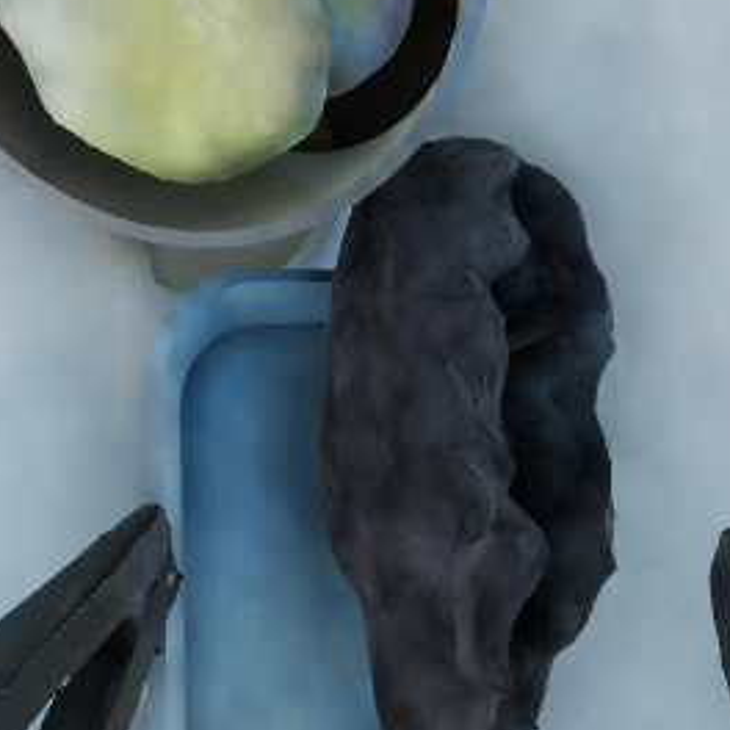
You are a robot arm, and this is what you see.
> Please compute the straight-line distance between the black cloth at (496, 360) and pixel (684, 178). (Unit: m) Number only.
0.076
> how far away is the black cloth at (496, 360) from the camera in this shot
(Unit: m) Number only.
0.101
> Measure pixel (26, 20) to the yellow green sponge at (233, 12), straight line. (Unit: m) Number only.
0.027
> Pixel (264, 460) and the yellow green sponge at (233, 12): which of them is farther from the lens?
pixel (264, 460)
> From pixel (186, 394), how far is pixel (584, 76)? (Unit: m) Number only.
0.120
